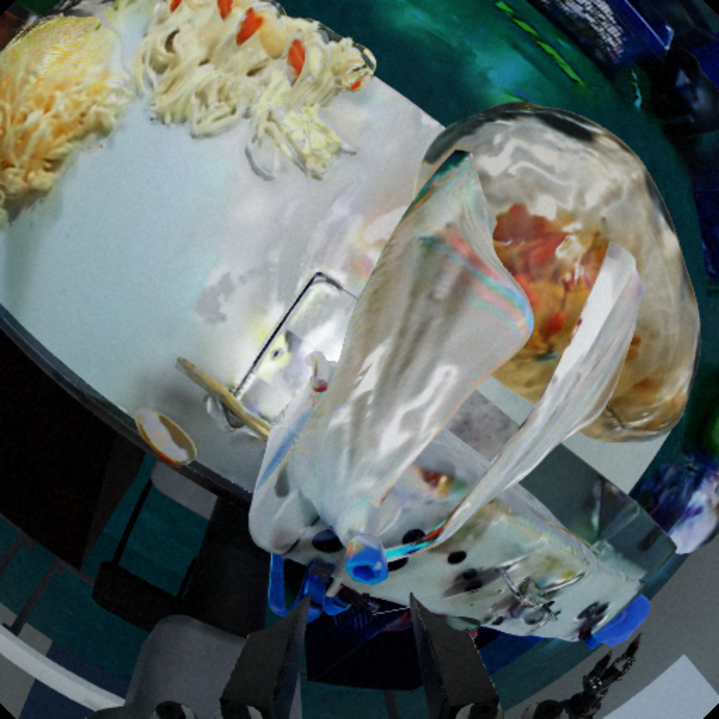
Depth check: is the spot at (10, 410) in front of the spot at (589, 513) from the camera's point of view? Format: JSON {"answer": false}
Compare the depth of the spot at (611, 364) and the spot at (247, 52); which is closer to the camera? Format: JSON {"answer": "spot at (611, 364)"}
Along the viewing direction, how far away is the spot at (360, 569)? Use centimetres. Format: JSON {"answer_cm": 11.1}
need distance the spot at (10, 410) to the spot at (589, 513)
Use centimetres. Format: JSON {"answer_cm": 98.6}
What is the true 3D distance from the spot at (611, 229) to the spot at (360, 569)? Use centimetres. Format: JSON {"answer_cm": 28.1}
Has the spot at (104, 476) got more than 94 cm of space between it and the camera? Format: JSON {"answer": false}
